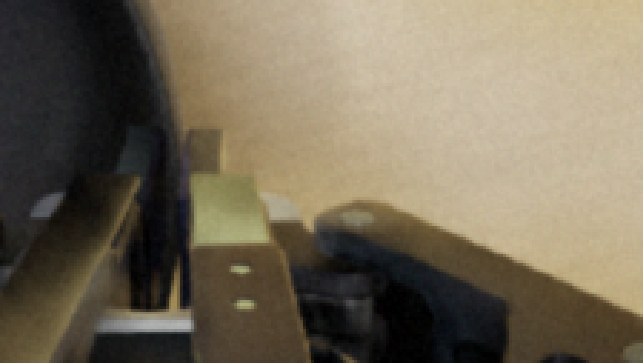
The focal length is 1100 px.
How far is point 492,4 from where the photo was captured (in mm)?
244

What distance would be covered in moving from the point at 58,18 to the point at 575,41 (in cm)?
11.4

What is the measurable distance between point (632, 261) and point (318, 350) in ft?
0.49

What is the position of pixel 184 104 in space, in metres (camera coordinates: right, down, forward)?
(-0.032, -0.018, 0.258)

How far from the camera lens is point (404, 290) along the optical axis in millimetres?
162

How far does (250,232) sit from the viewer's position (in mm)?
143

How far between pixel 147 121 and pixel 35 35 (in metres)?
0.04

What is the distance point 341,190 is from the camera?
26.3 centimetres

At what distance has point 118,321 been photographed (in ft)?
0.43

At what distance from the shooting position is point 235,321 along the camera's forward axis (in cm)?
12.0

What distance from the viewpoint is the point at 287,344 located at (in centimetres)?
11.6

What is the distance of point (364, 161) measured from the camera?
0.26 m

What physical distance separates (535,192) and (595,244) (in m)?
0.02

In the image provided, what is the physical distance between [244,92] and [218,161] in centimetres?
7.2

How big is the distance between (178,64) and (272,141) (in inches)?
1.13

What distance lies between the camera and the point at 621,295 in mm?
268

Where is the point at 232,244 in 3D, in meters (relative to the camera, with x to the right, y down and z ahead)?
(-0.011, 0.008, 0.139)

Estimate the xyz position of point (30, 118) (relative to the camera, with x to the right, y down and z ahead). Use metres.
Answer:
(-0.068, -0.015, 0.252)
